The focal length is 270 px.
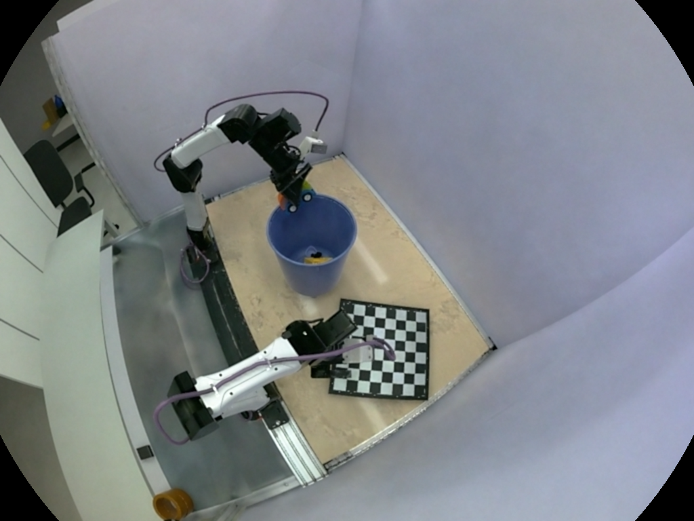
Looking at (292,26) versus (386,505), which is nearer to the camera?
(386,505)

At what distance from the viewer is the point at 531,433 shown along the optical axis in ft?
0.85

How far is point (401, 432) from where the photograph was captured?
687 millimetres

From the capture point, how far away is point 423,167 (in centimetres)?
88.1

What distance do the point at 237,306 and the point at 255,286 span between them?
0.10 meters

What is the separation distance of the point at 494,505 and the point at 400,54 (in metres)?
1.09

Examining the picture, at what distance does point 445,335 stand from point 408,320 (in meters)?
0.15

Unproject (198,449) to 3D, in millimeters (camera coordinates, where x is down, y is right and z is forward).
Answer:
(578, -453, 587)

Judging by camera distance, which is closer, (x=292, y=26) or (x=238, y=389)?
(x=238, y=389)

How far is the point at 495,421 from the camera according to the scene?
1.237 feet

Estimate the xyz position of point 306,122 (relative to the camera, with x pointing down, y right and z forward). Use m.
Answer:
(-0.615, -0.180, 1.077)

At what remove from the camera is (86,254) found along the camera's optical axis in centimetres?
89.0

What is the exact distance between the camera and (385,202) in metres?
1.19

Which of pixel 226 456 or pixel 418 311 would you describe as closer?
pixel 226 456

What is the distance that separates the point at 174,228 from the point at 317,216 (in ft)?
2.15

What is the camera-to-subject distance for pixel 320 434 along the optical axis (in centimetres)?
67.6

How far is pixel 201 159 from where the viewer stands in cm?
93.2
